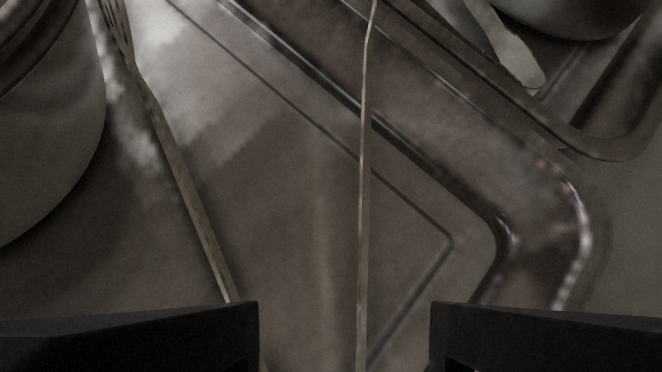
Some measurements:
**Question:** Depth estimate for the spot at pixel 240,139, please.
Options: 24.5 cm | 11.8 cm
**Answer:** 24.5 cm

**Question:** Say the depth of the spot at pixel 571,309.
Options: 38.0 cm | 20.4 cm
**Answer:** 20.4 cm

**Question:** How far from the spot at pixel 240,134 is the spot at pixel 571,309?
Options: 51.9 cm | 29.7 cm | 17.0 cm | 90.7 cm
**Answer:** 17.0 cm

